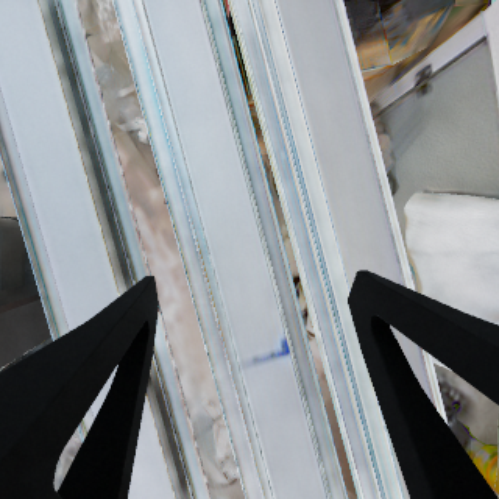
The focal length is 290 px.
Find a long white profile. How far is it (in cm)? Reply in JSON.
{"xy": [172, 102], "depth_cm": 21.0}
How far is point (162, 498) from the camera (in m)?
0.214
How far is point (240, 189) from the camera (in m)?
0.216
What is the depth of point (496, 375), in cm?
4.9
